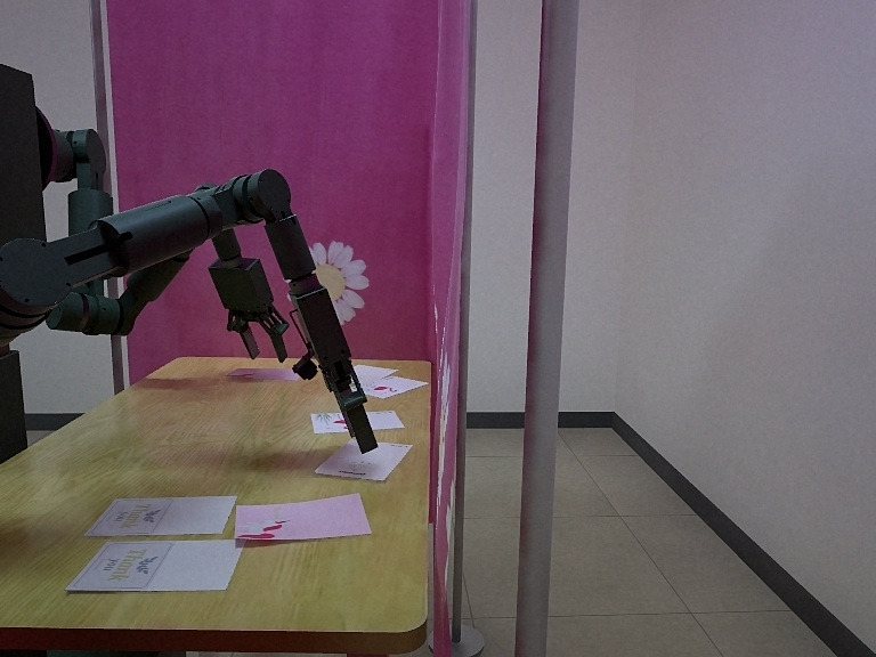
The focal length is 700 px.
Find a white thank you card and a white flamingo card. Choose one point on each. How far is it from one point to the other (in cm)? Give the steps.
White thank you card: at (193, 561), depth ~ 68.0 cm
White flamingo card: at (382, 390), depth ~ 130.8 cm
Gap across the image ~ 17.4 cm
Depth gap = 130.8 - 68.0 = 62.8 cm
Total distance = sqrt(gap across the image**2 + depth gap**2) = sqrt(17.4**2 + 62.8**2) = 65.2 cm
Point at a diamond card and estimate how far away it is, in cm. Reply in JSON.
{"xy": [361, 464], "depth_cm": 93.7}
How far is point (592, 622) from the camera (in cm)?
186.2
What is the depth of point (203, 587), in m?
0.635
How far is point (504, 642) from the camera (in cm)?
176.8
